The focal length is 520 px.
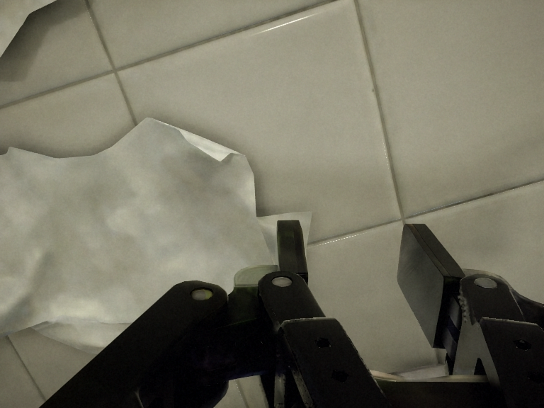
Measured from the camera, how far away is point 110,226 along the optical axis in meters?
0.250

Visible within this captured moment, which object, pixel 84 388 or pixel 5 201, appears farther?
pixel 5 201

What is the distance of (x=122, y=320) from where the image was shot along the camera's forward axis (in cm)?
26.4

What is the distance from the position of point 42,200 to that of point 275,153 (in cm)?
11.2

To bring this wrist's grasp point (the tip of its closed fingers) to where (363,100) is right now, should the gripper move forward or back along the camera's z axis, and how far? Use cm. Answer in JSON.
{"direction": "forward", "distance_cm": 7.3}

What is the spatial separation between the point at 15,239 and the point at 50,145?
0.048 m

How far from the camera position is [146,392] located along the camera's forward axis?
0.302ft

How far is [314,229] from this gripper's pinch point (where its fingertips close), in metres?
0.096

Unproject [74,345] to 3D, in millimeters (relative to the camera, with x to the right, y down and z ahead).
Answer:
(-107, 77, 285)

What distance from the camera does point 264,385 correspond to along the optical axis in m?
0.121

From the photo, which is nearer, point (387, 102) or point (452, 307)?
point (452, 307)

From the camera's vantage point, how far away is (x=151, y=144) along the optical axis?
0.789 feet

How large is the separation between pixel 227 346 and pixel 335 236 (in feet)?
0.517

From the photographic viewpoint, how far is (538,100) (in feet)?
0.805

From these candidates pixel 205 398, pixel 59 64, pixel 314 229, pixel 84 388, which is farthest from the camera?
pixel 314 229

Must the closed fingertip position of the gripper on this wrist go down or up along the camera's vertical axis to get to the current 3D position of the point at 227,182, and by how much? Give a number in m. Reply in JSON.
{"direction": "up", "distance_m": 0.025}

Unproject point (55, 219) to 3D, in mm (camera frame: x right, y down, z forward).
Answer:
(-103, 7, 250)

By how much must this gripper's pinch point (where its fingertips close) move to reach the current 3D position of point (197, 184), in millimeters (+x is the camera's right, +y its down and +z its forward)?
(-60, -24, 79)

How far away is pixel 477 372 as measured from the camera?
4.05 inches

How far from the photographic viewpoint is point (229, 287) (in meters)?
0.265

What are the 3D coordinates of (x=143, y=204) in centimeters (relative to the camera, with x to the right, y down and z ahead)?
(-6.1, 0.0, 24.8)

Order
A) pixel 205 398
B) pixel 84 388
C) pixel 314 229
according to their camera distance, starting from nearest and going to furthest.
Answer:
pixel 84 388 < pixel 205 398 < pixel 314 229

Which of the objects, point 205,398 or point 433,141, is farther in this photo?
point 433,141

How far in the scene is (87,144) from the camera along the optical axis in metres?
0.248

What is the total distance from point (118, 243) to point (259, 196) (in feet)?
0.235

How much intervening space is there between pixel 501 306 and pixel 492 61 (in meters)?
0.159

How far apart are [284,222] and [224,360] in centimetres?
5.3
